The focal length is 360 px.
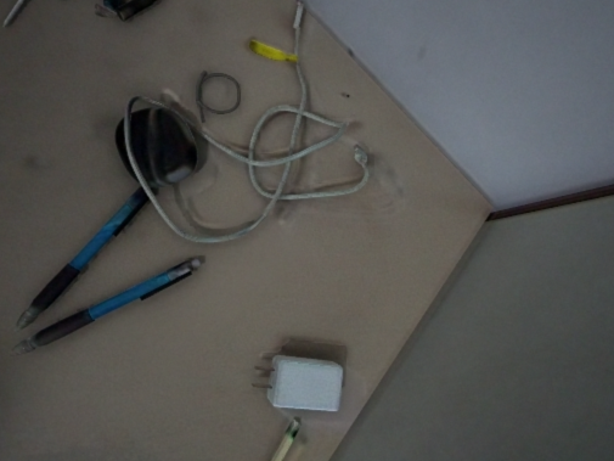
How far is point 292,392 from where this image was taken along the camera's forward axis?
0.287 metres

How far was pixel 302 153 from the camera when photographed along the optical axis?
278 mm

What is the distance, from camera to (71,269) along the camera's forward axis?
259mm

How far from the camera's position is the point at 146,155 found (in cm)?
27.4

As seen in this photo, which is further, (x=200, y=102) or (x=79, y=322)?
(x=200, y=102)

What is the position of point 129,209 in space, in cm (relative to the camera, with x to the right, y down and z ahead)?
(-14.1, -1.6, 27.8)

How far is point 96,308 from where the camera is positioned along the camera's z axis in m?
0.262

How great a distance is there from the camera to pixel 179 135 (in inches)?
11.22

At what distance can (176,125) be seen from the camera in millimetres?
286

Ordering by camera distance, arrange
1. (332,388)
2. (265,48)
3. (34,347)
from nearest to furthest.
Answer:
(34,347), (332,388), (265,48)

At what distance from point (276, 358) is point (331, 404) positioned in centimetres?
5.7

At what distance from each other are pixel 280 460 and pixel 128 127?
28.4 centimetres

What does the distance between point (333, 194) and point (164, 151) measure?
0.144 meters

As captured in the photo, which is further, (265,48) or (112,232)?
(265,48)

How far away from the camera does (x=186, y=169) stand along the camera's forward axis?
11.30 inches

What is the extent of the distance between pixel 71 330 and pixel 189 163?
0.150 meters

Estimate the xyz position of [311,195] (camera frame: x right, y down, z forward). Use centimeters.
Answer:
(0.3, -3.1, 31.3)
